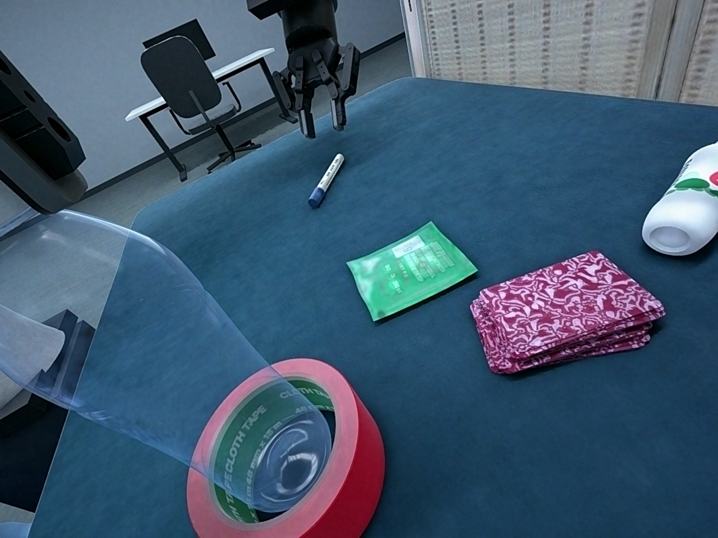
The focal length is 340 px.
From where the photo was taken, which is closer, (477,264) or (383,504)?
(383,504)

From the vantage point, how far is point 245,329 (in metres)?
0.334

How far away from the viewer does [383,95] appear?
0.776 meters

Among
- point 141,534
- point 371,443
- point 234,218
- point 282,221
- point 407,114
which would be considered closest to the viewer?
point 371,443

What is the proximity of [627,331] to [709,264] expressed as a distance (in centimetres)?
8.4

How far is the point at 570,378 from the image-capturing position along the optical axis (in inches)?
7.89

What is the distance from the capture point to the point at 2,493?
38.6 centimetres

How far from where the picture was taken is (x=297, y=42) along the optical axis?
47.9 cm

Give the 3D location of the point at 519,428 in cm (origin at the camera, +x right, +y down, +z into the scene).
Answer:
(8.9, 8.9, 19.0)

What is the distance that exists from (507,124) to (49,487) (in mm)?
614

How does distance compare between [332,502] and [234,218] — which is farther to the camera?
[234,218]

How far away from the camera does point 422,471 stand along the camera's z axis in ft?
0.626

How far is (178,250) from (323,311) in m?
0.333

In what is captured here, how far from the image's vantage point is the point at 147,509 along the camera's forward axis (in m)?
0.230

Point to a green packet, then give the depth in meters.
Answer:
[406,286], 0.291 meters

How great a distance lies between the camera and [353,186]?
0.485m

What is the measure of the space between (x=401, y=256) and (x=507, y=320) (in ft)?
0.401

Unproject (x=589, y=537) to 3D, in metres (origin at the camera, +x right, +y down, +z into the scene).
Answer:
(0.101, 0.118, 0.150)
